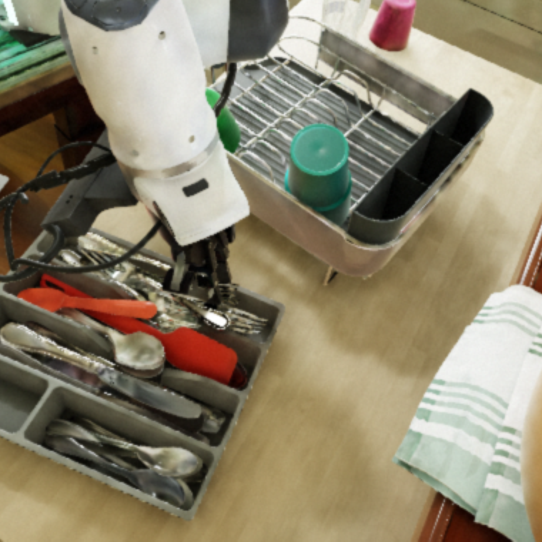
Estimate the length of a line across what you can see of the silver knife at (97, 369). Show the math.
Physical span ≈ 23.8 cm
Edges: (1, 328), (200, 414)
Apparent span = √((200 - 1)² + (414 - 328)²) = 217 px
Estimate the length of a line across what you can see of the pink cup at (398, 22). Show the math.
Physical span ≈ 6.7 cm
Edges: (376, 13), (411, 28)
Apparent span = √((411 - 376)² + (28 - 13)²) = 38 px
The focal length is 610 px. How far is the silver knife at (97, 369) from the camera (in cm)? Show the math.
Depth = focal length × physical span / apparent span = 610 × 23.8 / 217 = 66.9 cm
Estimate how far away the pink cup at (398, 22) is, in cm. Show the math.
Depth = focal length × physical span / apparent span = 610 × 6.7 / 38 = 107.6 cm
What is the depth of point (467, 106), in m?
0.852
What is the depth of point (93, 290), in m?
0.716
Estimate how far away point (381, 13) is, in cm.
108.1
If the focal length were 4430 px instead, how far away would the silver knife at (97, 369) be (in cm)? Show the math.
Depth = focal length × physical span / apparent span = 4430 × 23.8 / 217 = 485.9 cm
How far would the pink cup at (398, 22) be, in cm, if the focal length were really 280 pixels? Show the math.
Depth = focal length × physical span / apparent span = 280 × 6.7 / 38 = 49.4 cm
